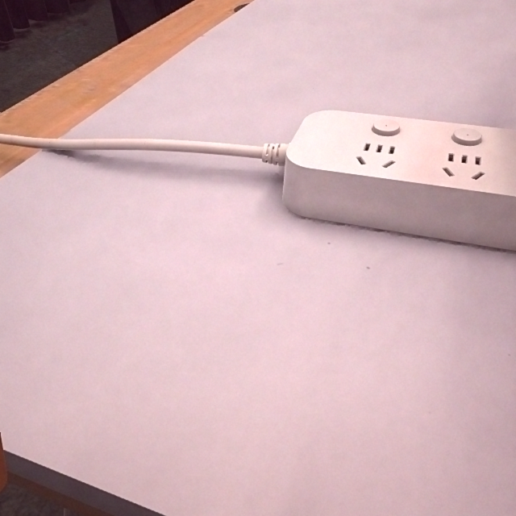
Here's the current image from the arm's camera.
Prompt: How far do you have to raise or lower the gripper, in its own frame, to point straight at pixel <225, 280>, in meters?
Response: 0.041 down

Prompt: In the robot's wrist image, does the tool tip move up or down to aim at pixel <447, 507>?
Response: down

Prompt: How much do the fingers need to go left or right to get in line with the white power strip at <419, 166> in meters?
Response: 0.072 to the right

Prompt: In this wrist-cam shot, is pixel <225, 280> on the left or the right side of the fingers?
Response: left

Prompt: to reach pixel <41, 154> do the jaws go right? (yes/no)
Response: No

